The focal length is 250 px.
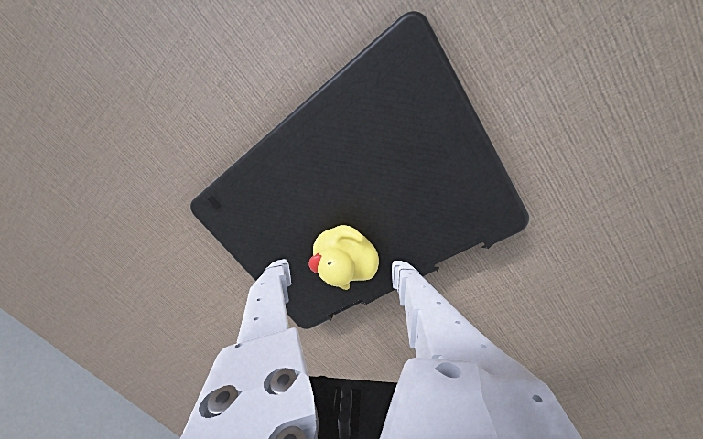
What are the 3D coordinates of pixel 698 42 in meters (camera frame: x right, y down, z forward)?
(0.140, -0.071, 0.100)

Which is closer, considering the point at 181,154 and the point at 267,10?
the point at 267,10

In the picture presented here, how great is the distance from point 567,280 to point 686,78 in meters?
0.106

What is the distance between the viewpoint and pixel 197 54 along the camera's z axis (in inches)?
5.07

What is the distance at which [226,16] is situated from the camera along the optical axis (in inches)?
4.73

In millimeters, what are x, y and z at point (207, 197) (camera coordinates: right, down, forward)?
(-80, -12, 138)

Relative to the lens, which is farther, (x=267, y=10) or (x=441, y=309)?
(x=267, y=10)

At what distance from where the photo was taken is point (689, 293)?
0.463 ft

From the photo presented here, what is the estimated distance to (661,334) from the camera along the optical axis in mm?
154

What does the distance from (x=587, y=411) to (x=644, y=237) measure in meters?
0.147

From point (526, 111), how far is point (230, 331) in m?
0.252

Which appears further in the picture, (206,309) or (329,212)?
(206,309)

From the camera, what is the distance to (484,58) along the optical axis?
112 mm

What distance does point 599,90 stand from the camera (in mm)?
111

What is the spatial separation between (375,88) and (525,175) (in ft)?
0.294

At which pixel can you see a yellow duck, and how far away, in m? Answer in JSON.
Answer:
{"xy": [341, 251], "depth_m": 0.116}

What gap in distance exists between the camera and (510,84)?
11.5 centimetres

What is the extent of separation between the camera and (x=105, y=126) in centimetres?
15.2
